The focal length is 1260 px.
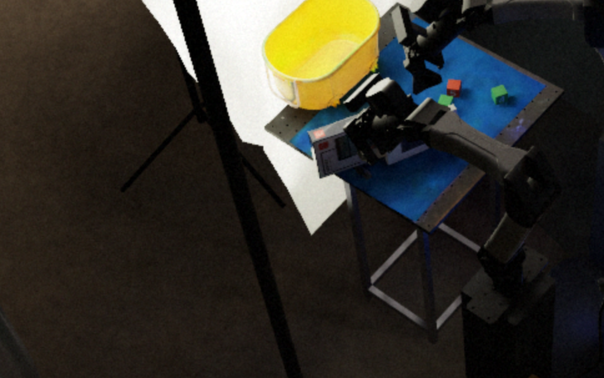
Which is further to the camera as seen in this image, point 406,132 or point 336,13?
point 336,13

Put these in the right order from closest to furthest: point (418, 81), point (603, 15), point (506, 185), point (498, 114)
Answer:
1. point (506, 185)
2. point (603, 15)
3. point (418, 81)
4. point (498, 114)

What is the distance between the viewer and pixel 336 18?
3.092 m

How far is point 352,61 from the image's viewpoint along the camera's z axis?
2.929 meters

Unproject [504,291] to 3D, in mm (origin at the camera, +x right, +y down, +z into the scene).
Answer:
(419, 211, 2614)

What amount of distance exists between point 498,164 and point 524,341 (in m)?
0.563

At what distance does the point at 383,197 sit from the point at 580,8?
61.6cm

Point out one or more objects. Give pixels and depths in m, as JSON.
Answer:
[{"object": "yellow bin", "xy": [322, 67], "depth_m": 3.070}]

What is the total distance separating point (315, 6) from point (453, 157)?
0.521 m

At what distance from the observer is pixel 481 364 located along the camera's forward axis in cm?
285.8

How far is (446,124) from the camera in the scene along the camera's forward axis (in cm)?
235.6

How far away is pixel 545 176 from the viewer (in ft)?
7.537

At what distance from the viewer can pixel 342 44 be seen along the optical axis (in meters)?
3.106

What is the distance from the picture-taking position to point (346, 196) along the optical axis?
3159 millimetres

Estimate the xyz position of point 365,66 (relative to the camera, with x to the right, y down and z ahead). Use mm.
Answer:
(149, -290, 2984)

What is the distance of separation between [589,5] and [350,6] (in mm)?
730

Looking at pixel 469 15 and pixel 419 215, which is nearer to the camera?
pixel 469 15

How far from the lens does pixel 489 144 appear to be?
231.4cm
